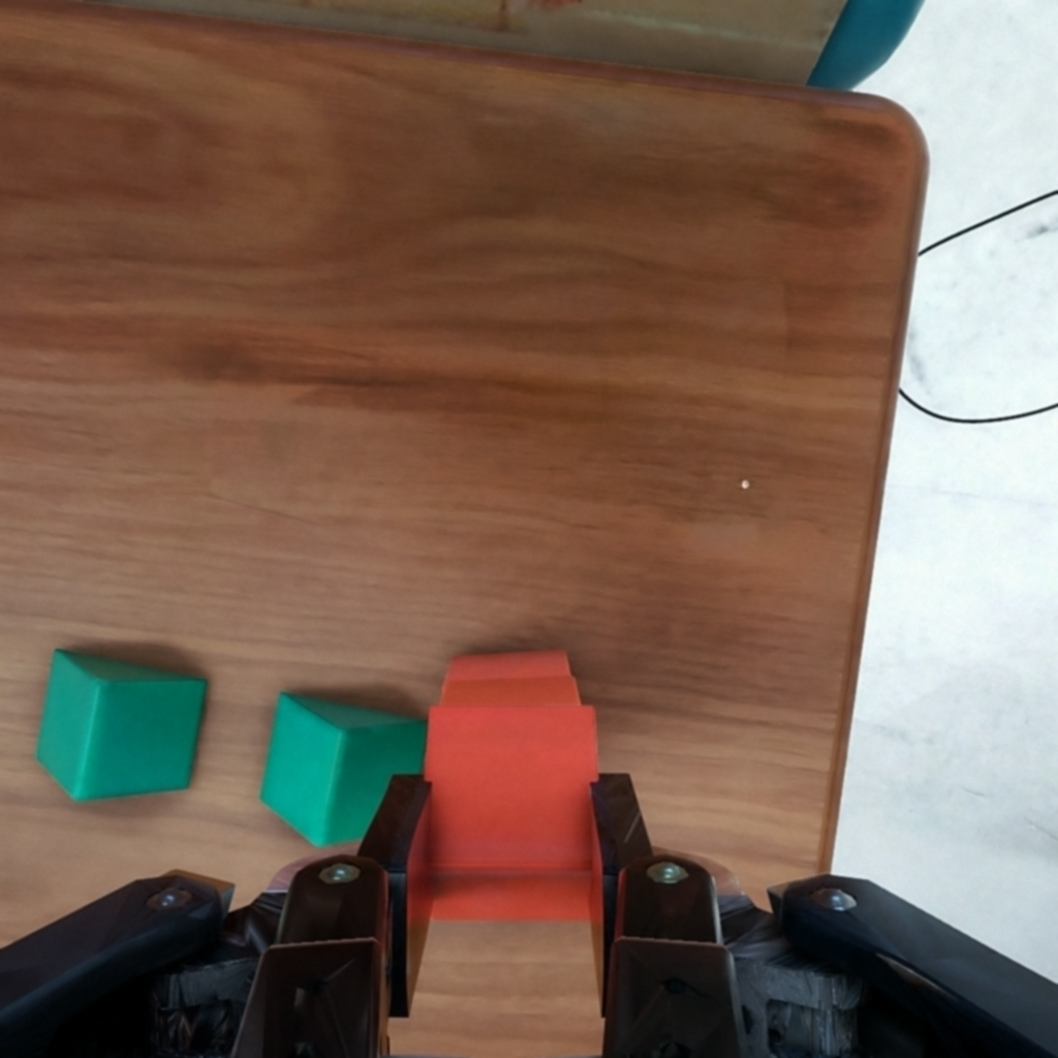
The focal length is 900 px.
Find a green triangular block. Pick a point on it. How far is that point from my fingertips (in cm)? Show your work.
Where the fingertips would meet: pixel (511, 828), depth ≈ 15.6 cm
Green triangular block: pixel (131, 715), depth ≈ 21.7 cm
Ahead = object depth - fingertip depth = 21.7 - 15.6 = 6.1 cm
Right of the fingertips ≈ -9.2 cm
Down from the fingertips ≈ -0.7 cm
Distance = √(ahead² + right² + down²) = √(6.1² + (-9.2)² + (-0.7)²) = 11.1 cm
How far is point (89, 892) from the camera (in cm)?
23.5
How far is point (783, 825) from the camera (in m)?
0.236
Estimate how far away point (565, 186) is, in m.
0.221
